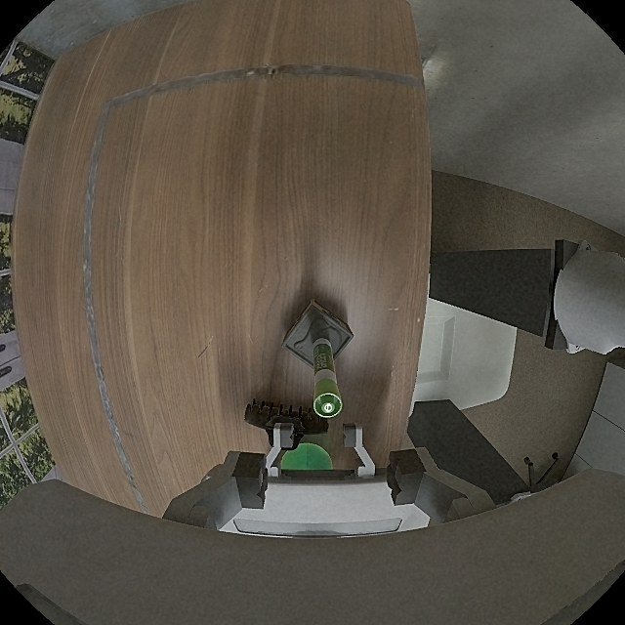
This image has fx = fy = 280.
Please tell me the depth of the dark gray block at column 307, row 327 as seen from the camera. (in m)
0.280m

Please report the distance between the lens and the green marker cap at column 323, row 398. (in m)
0.162m

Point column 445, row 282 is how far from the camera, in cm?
70.5cm

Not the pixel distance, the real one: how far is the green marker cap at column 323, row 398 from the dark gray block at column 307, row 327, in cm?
12.4cm

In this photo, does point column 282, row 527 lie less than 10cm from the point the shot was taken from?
no

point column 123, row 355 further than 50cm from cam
no

